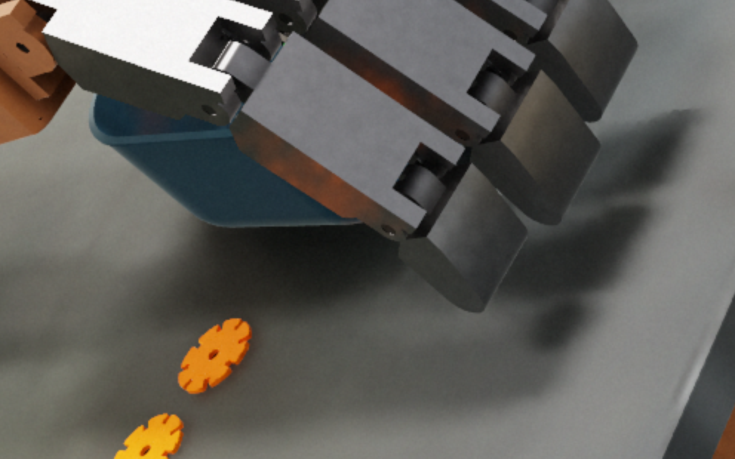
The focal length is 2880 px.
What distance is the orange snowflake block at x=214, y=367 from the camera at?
1006 mm

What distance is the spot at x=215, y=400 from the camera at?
996 mm

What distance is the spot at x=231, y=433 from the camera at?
973 mm

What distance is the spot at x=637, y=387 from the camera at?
839 mm

